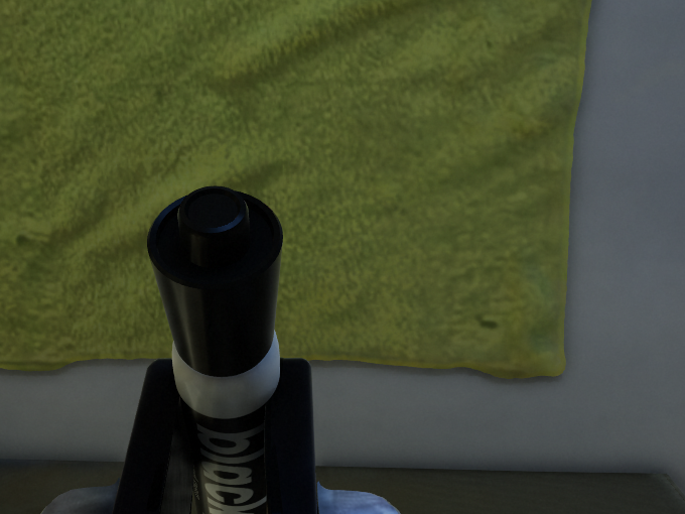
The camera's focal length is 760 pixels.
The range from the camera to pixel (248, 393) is 117 mm.
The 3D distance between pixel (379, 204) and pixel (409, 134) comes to 40 mm.
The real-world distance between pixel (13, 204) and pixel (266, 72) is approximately 153 mm.
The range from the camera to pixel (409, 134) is 400 mm.
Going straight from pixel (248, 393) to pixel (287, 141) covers 292 mm.
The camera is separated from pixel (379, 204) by 410 mm.
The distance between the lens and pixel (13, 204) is 395 mm.
